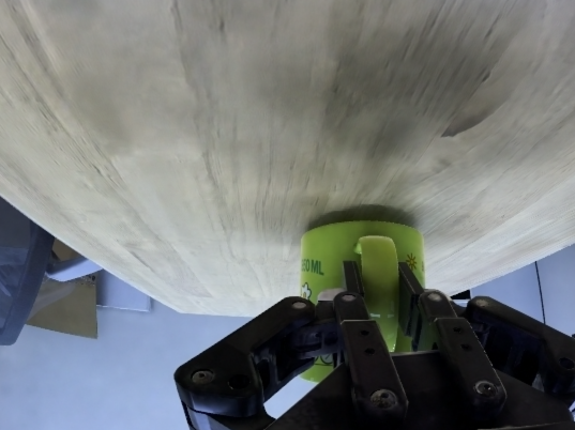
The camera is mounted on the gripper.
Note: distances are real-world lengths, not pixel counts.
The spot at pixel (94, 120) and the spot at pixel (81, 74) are 2.8 cm apart.
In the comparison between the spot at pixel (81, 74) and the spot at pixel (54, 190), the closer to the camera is the spot at pixel (81, 74).
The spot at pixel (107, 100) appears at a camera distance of 11.3 cm.
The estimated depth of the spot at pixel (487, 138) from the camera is 12.7 cm.
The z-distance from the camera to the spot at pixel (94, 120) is 12.4 cm.
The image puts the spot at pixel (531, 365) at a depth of 9.1 cm.
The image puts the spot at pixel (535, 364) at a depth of 8.9 cm.
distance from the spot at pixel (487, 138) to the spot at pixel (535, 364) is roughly 9.6 cm
